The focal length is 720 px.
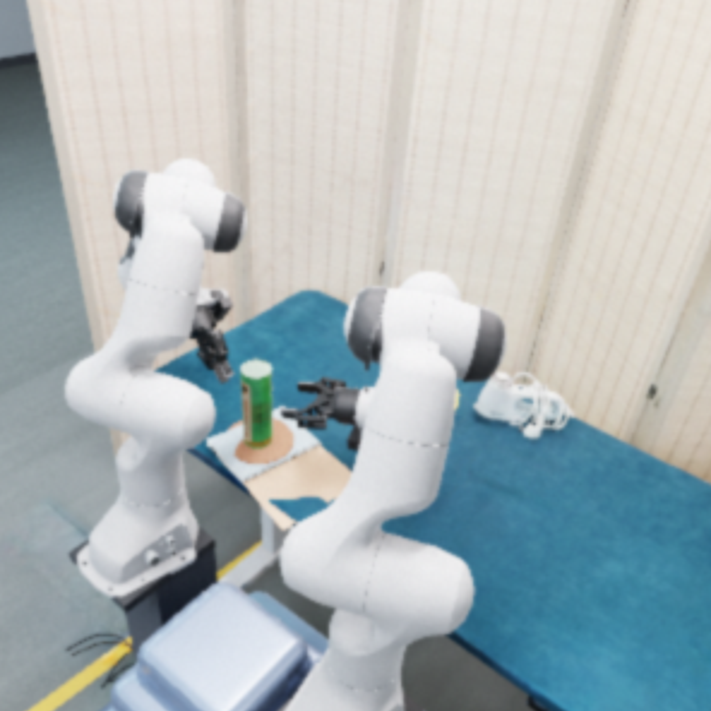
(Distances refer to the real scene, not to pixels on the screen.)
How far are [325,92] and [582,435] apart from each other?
109.1cm

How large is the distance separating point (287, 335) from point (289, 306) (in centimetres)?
14.8

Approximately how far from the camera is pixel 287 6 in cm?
182.2

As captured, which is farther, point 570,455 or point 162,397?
point 570,455

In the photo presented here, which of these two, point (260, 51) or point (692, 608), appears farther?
point (260, 51)

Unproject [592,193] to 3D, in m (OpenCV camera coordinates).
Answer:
(0.600, -0.410, 1.831)

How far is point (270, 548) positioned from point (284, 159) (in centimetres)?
117.7

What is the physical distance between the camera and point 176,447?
1148mm

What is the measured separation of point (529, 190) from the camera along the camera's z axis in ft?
6.258

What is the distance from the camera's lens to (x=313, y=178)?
204.2 cm

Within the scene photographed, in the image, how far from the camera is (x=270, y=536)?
7.252 feet

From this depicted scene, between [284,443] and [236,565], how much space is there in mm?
785

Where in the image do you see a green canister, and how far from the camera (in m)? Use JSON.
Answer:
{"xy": [263, 433], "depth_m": 1.565}

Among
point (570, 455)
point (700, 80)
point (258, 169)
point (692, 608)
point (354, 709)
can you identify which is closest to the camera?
point (354, 709)

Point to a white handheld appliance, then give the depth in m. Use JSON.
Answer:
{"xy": [515, 409], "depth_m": 1.719}

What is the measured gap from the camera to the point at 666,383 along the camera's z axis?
1.674 meters

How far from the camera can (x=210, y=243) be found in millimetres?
1216

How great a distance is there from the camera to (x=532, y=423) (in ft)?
5.703

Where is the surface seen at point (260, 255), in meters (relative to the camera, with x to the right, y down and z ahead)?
(-0.297, -0.309, 2.267)
